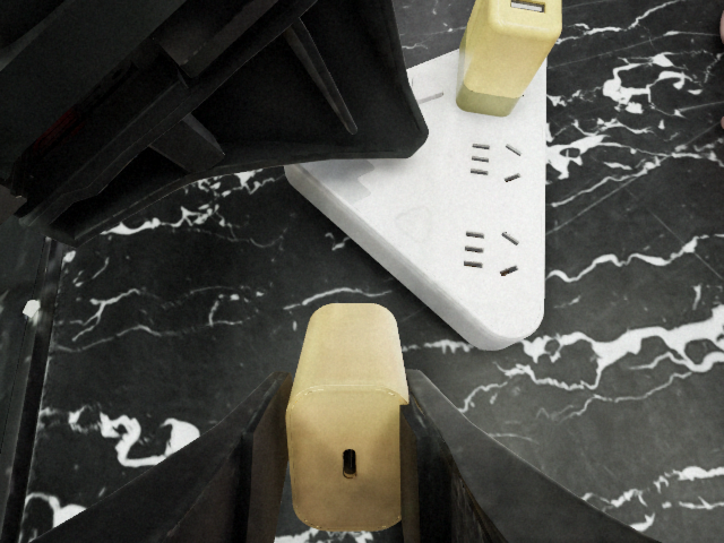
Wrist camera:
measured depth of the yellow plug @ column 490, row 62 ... 158 millimetres
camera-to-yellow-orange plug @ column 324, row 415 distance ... 90 millimetres
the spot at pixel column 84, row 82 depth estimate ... 74 millimetres
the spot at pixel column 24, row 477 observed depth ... 213 millimetres
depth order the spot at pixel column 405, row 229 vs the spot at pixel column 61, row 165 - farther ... The spot at pixel column 405, row 229
